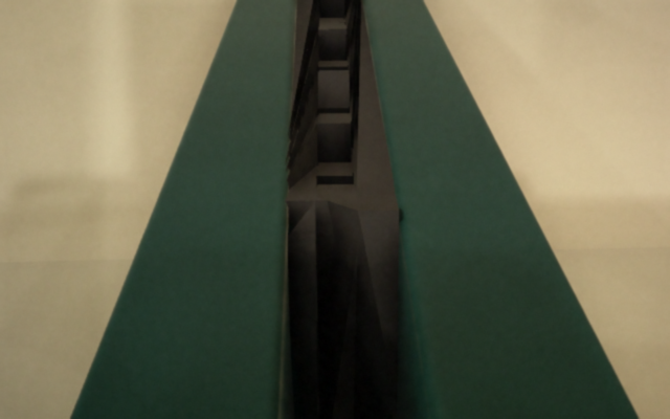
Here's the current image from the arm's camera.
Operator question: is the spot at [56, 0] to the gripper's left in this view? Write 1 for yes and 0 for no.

1

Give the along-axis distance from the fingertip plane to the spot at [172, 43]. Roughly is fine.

Approx. 1 cm

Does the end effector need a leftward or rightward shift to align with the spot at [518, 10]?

Right

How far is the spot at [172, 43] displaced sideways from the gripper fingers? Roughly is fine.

Left by 2 cm

